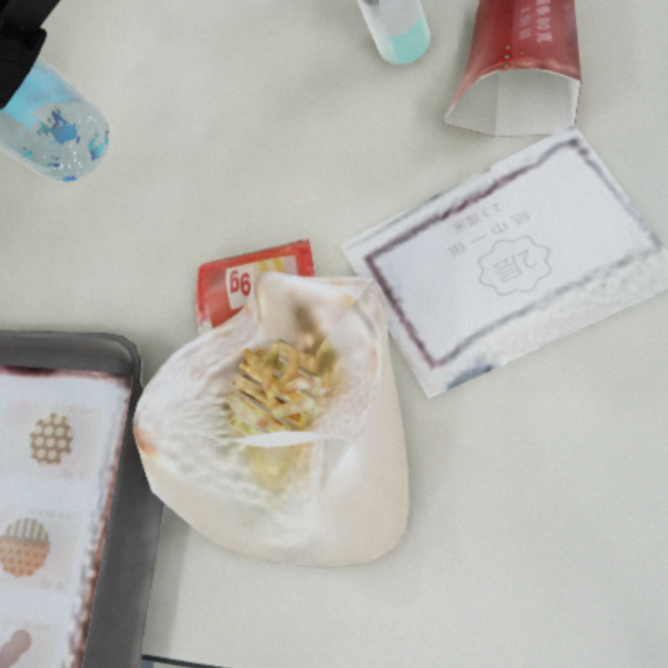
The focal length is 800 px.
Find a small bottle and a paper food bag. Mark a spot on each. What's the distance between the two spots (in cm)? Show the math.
Small bottle: pixel (403, 26), depth ~ 54.3 cm
Paper food bag: pixel (350, 430), depth ~ 45.8 cm
Gap in the image plane ~ 26.1 cm
Depth gap = 54.3 - 45.8 = 8.5 cm
Total distance = sqrt(gap in the image plane**2 + depth gap**2) = sqrt(26.1**2 + 8.5**2) = 27.4 cm
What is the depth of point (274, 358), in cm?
49.8
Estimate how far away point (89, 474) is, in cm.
54.3
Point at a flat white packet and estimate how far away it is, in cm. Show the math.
Location: (473, 274)
Edges: (470, 176), (554, 341)
Apparent size = sqrt((554 - 470)**2 + (341 - 176)**2) = 185 px
True size ~ 12.6 cm
Distance from the camera = focal length * true size / apparent size = 800 * 12.6 / 185 = 54.5 cm
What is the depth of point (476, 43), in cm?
55.1
